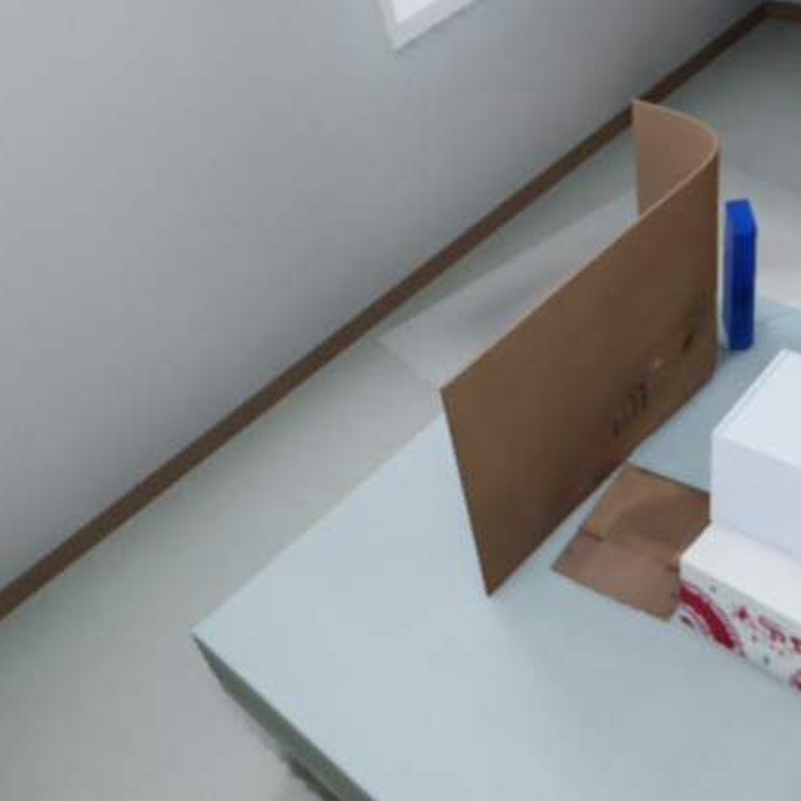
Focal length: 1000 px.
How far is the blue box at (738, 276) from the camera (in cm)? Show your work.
Real size ≈ 33.9 cm
Edge pixels: (737, 350), (741, 199)
Size in pixels = √((741 - 737)² + (350 - 199)²) = 151 px
Depth = focal length × real size / size in pixels = 1000 × 33.9 / 151 = 224.5 cm
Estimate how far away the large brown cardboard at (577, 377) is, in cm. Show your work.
Real size ≈ 82.9 cm
Edge pixels: (473, 533), (719, 169)
Size in pixels = √((719 - 473)² + (533 - 169)²) = 439 px
Depth = focal length × real size / size in pixels = 1000 × 82.9 / 439 = 188.8 cm
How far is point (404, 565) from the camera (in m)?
2.031
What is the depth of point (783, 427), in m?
1.551
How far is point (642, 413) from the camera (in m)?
2.070
